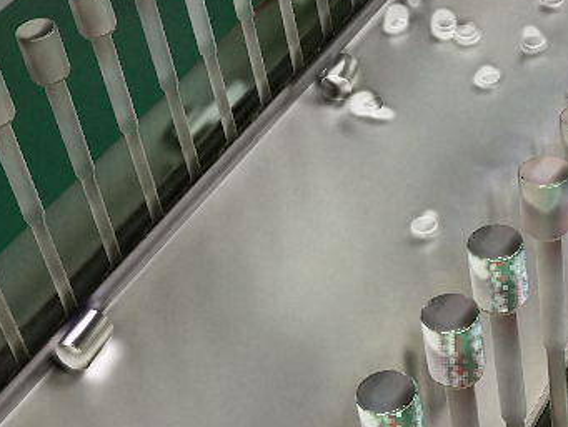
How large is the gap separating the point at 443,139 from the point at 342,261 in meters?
0.149

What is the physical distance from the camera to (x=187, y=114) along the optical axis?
1.062 meters

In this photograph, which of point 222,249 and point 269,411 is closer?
point 269,411

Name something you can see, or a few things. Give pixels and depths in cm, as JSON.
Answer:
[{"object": "peg", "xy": [463, 416], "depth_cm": 56.8}]

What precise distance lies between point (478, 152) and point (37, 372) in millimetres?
358

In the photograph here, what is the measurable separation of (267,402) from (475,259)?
0.275 metres

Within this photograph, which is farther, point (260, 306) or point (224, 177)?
point (224, 177)

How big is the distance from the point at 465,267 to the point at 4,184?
47.4cm

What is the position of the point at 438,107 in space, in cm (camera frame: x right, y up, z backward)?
(12.3, 8.4, -100.9)

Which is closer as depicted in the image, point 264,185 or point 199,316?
point 199,316

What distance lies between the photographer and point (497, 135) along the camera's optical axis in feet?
3.174

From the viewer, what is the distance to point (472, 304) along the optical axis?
0.539 m

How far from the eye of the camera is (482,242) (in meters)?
0.567

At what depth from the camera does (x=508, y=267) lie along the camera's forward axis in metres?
0.561

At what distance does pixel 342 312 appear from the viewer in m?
0.851

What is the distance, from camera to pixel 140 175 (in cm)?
92.4

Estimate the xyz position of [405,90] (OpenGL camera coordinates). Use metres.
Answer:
(0.099, 0.100, -1.035)

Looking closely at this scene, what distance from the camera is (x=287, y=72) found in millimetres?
1117
